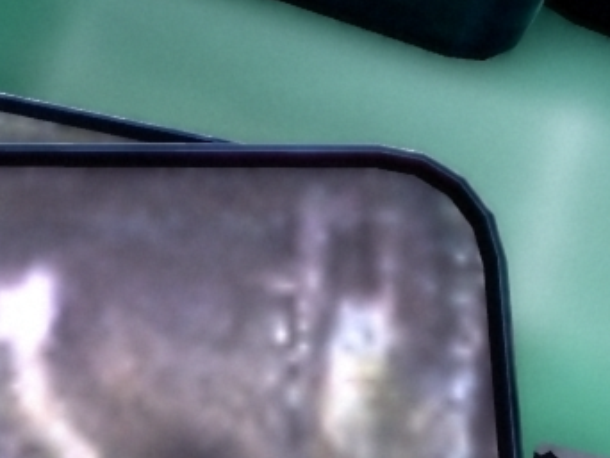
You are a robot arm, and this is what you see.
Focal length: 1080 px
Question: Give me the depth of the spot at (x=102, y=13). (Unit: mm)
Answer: 171

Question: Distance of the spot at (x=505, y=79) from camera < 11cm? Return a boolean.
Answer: False

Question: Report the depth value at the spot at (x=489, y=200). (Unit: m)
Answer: 0.165

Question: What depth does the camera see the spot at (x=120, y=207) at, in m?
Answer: 0.096

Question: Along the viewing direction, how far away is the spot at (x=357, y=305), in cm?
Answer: 9.6

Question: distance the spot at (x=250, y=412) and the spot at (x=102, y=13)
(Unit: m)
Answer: 0.097

